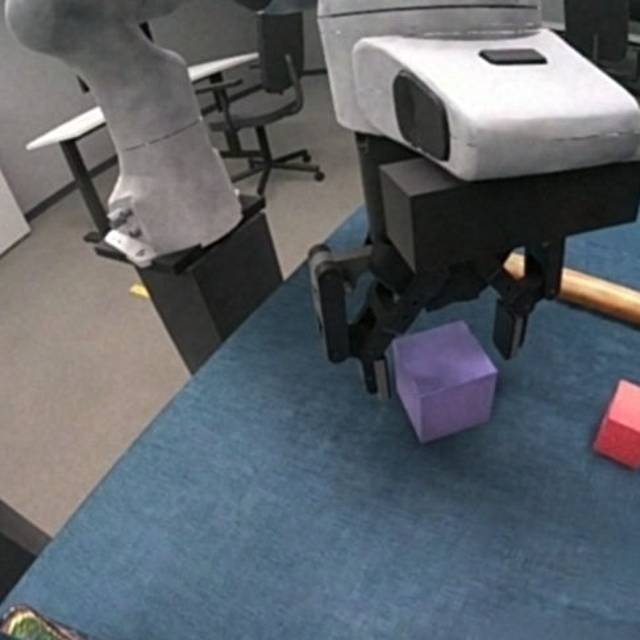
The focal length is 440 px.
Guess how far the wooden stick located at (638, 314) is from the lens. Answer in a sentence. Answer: I'd say 302 millimetres.
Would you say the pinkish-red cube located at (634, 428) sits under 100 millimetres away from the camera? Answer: Nope.
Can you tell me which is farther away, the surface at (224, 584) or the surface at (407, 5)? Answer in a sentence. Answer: I'd go with the surface at (224, 584).
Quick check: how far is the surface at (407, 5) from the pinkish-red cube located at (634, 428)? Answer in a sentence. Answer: That's roughly 245 millimetres.
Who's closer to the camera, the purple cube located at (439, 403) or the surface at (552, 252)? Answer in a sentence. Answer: The surface at (552, 252) is nearer.
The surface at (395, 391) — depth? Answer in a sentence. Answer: That's 313 millimetres.
